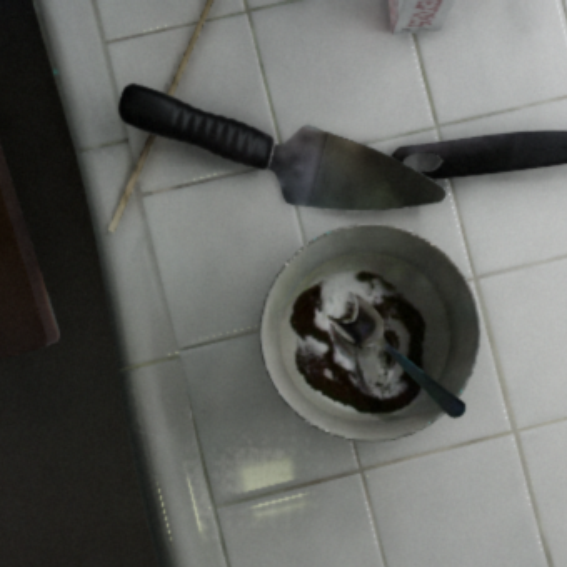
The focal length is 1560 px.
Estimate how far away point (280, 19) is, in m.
1.11
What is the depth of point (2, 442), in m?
1.98
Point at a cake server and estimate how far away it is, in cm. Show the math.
Pixel: (319, 177)
Endpoints: (120, 99), (416, 206)
Span in pixels = sqrt((416 - 120)^2 + (206 - 99)^2) = 315 px
Physical span: about 21.5 cm
Distance from the camera = focal length * physical span / span in pixels = 1560 * 21.5 / 315 = 106.5 cm
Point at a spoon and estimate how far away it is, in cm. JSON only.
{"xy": [361, 331], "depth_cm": 108.0}
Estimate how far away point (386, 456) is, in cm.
108.7
